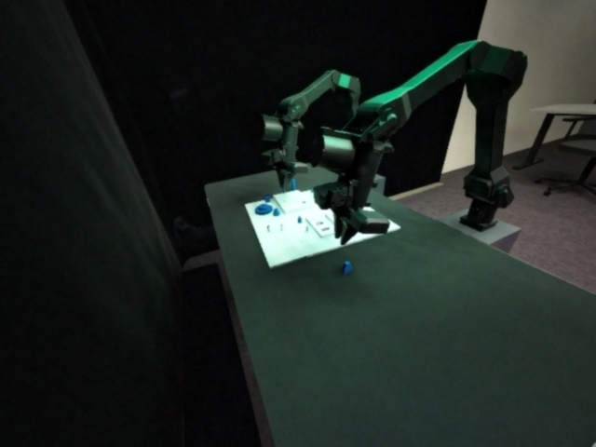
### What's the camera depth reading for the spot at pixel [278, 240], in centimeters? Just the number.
61.2

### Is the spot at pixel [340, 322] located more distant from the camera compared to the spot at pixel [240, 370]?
no

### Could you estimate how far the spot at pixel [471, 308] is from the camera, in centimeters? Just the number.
39.6

